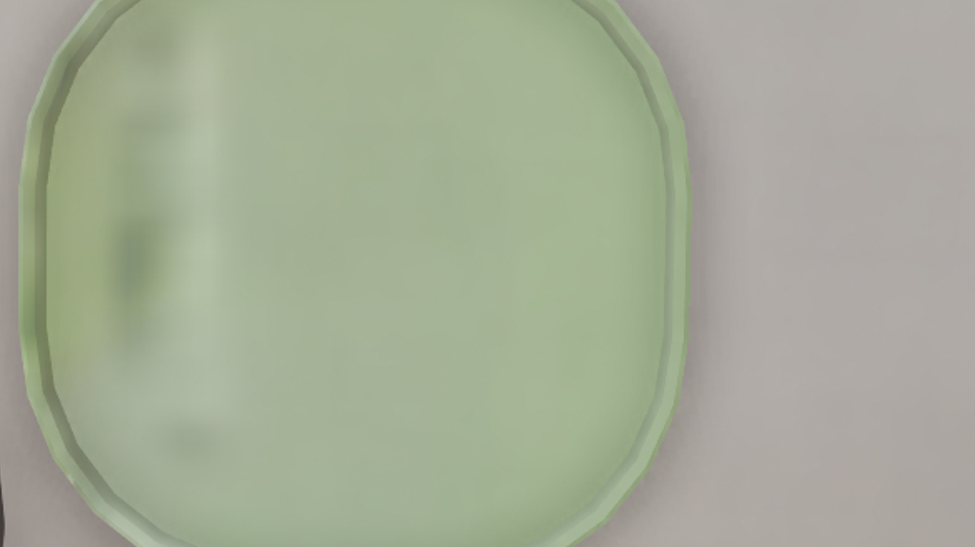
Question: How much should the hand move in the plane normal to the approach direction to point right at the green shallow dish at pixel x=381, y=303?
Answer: left: 0.014 m, up: 0.000 m

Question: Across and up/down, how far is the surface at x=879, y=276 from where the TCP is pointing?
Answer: right: 0.036 m, up: 0.002 m

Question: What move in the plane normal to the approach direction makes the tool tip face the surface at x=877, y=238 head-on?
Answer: right: 0.036 m, up: 0.006 m

